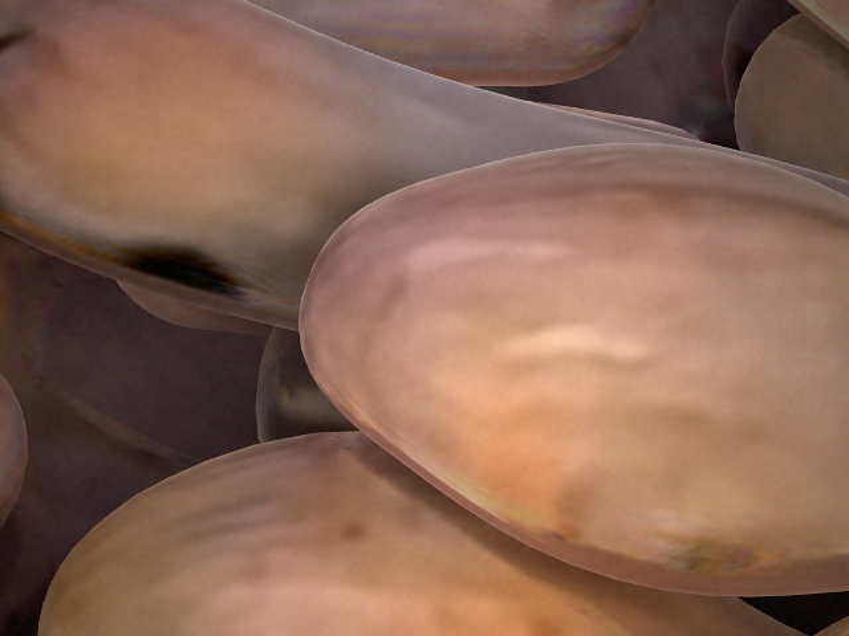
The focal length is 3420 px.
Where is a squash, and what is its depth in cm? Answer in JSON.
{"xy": [628, 367], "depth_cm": 87.7}
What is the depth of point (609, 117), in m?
1.160
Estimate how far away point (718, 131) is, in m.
1.251
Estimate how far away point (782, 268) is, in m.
0.890
